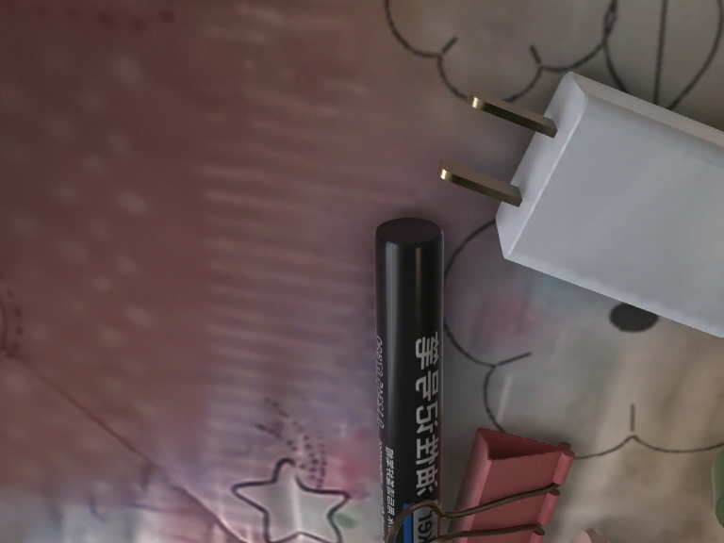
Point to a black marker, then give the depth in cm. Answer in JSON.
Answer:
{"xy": [416, 263], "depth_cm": 13.7}

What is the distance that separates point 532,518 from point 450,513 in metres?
0.026

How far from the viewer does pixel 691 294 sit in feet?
0.418

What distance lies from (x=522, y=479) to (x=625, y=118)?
8.6cm

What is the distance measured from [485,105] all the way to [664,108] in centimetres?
3.3

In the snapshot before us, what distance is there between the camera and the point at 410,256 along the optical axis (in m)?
0.136

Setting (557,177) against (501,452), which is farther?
(501,452)

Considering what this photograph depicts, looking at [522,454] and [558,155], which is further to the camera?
[522,454]

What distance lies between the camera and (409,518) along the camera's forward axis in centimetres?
16.4

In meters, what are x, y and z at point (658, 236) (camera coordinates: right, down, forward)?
(0.049, -0.006, 0.123)

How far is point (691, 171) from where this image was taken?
0.117 metres

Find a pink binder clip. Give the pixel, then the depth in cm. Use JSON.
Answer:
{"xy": [509, 463], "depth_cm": 16.1}

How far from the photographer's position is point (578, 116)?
115mm

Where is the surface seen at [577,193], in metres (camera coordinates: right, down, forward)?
(0.035, -0.013, 0.121)

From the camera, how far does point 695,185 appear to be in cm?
11.8

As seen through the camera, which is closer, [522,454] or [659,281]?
[659,281]

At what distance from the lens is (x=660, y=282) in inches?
4.99

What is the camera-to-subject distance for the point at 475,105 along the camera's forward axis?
0.123m

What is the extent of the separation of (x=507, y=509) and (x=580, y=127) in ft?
0.305

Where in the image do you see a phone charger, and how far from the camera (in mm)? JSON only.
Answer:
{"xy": [601, 157], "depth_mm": 118}
